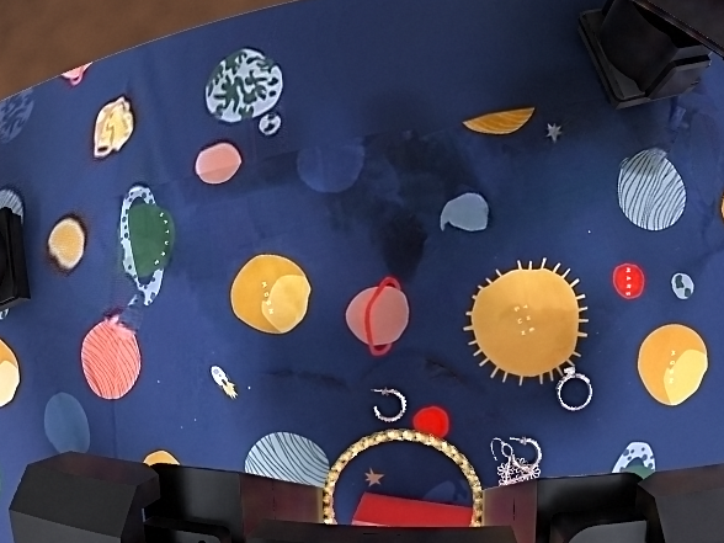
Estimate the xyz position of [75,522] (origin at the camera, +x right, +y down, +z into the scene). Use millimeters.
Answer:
(-64, 54, 98)

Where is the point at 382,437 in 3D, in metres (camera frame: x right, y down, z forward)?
(0.006, 0.059, 0.184)

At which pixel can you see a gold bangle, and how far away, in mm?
[370,441], 184 mm

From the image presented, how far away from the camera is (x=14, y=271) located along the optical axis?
0.312 m

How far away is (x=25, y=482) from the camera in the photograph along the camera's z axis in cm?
10.6

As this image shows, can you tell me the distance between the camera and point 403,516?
25.0cm

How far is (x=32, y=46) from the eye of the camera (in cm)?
98.8

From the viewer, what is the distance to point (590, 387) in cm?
27.4

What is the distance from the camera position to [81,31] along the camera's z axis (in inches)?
38.25

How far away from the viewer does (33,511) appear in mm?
100

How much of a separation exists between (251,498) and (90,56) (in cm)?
110.3

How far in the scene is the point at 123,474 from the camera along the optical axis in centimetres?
11.3
